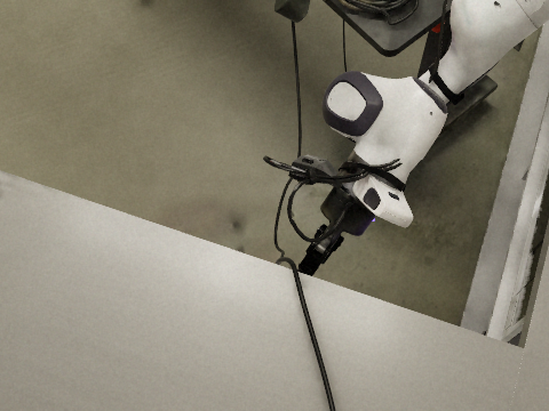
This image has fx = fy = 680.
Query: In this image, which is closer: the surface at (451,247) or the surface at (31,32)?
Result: The surface at (451,247) is closer to the camera.
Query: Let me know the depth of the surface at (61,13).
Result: Looks like 7.6 feet.
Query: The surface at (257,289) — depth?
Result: Around 3.1 feet.
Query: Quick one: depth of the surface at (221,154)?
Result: 6.8 feet, roughly.
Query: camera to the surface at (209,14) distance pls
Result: The depth is 7.5 feet.
